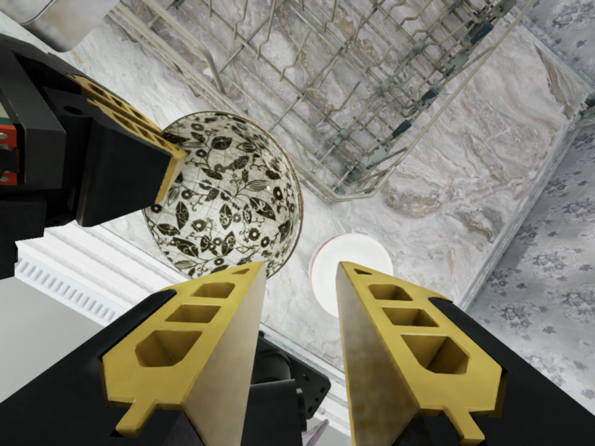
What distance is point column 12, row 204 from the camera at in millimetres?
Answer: I'd say 73 mm.
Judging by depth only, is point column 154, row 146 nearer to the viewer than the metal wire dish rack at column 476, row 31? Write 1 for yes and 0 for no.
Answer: 1
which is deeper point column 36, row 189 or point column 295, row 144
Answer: Point column 295, row 144, by depth.
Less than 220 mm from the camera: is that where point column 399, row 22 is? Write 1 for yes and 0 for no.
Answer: 0
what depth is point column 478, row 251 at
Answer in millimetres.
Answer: I'd estimate 422 mm.
